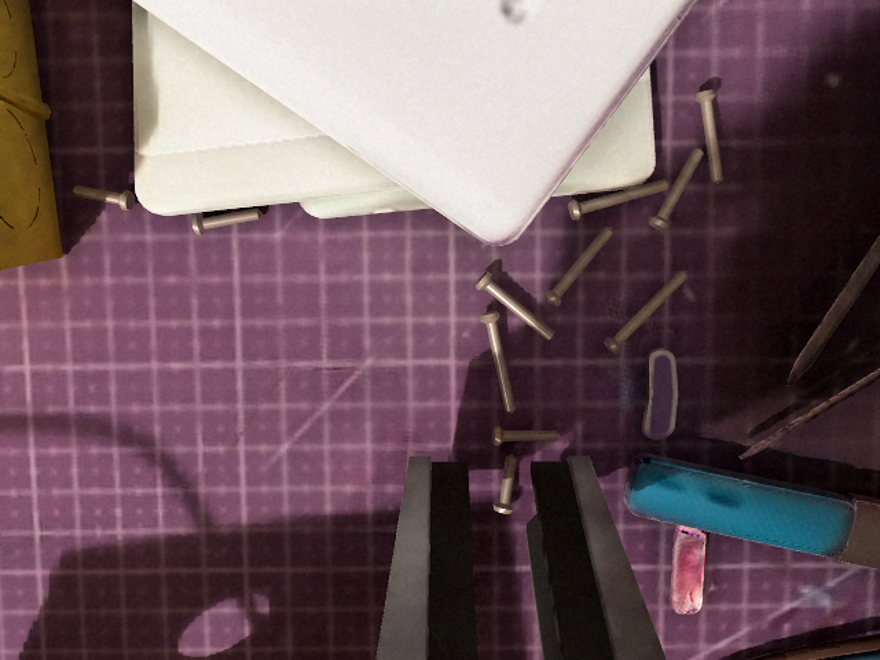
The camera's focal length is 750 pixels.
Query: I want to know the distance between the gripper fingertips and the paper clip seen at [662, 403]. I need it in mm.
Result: 45
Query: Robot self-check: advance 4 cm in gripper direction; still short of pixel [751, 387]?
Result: no
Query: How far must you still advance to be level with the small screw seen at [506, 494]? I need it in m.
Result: 0.013
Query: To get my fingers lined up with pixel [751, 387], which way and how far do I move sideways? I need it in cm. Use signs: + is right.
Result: 6.0
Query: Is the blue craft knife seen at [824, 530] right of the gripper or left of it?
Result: right
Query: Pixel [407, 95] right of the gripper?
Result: no
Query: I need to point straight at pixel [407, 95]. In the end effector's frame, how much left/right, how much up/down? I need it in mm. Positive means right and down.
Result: [-19, -76]
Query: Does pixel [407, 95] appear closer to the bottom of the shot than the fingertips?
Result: no
